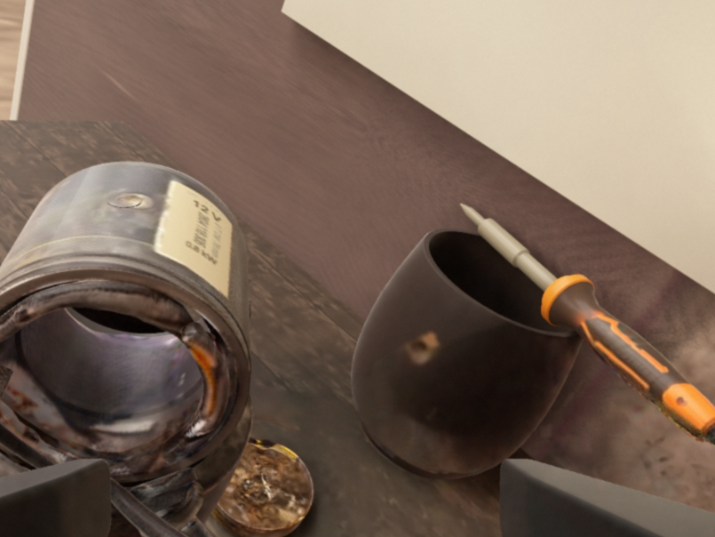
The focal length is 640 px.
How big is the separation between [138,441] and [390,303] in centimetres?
26.9

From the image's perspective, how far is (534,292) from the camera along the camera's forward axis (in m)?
0.53

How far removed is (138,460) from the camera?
0.702ft

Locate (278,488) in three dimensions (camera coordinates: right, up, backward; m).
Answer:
(-0.052, -0.144, -0.419)

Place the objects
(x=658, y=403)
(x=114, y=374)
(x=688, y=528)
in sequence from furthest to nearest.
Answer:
(x=658, y=403) > (x=114, y=374) > (x=688, y=528)

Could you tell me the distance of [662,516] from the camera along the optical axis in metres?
0.06

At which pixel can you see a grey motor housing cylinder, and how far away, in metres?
(151, 256), 0.180 metres

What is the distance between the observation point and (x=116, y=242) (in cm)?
18.1

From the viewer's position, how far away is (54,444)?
0.683 ft

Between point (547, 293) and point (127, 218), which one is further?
point (547, 293)

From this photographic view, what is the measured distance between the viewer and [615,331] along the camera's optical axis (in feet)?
1.32

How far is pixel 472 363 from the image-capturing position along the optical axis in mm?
419

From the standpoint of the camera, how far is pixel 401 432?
45.5 centimetres

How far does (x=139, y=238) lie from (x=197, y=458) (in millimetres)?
76

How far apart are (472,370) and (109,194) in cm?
28.0

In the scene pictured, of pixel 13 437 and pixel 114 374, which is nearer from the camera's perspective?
pixel 13 437

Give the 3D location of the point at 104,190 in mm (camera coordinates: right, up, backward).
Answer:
(-83, 25, -209)

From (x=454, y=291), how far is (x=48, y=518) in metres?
0.36
